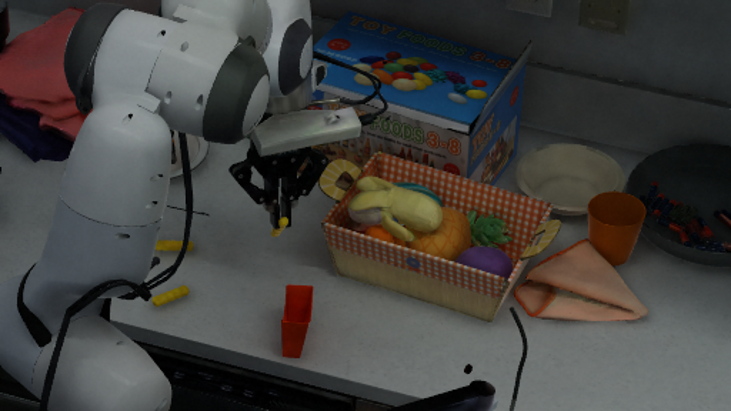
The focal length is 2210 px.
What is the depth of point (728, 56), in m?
3.13
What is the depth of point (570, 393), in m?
2.83
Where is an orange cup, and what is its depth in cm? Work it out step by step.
Location: (617, 241)
Edges: (601, 255), (622, 192)
Span in the image = sqrt((622 - 601)^2 + (255 - 192)^2) = 66 px
Physical span: about 9.3 cm
Depth = focal length * physical span / span in the image = 2210 * 9.3 / 66 = 311.4 cm
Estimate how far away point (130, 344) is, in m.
2.31
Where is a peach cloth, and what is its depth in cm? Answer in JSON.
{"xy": [584, 277], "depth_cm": 298.0}
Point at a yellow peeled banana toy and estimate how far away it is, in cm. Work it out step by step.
Location: (374, 196)
Edges: (357, 195), (438, 226)
Span in the image = sqrt((438 - 357)^2 + (226 - 195)^2) = 87 px
Physical span: about 11.6 cm
Depth = focal length * physical span / span in the image = 2210 * 11.6 / 87 = 294.7 cm
